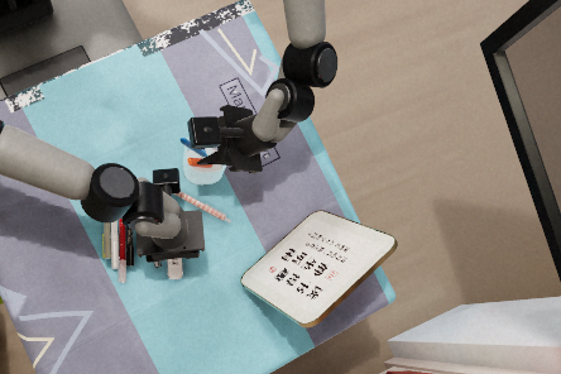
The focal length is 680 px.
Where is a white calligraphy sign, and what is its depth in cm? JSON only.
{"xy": [331, 243], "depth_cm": 110.5}
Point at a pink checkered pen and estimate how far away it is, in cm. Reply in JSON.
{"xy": [186, 197], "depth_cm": 117.2}
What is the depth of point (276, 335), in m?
1.178
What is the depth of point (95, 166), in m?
1.161
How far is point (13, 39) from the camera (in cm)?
151.8
